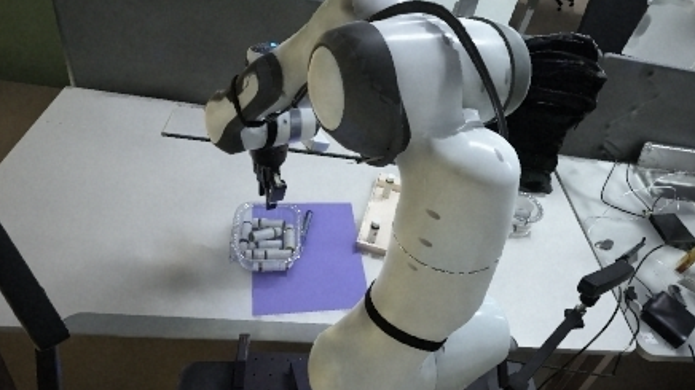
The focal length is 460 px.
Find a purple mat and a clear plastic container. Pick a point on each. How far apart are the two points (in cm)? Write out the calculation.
Purple mat: at (341, 276), depth ≈ 108.9 cm
Clear plastic container: at (260, 234), depth ≈ 104.2 cm
Difference across the image ≈ 20.7 cm
Depth difference = 108.9 - 104.2 = 4.7 cm
Distance = √(difference across the image² + depth difference²) = √(20.7² + 4.7²) = 21.2 cm
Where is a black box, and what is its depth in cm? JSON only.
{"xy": [665, 223], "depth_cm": 149.3}
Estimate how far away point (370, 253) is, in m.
1.161
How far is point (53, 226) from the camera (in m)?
1.014
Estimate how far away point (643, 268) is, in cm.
135.3
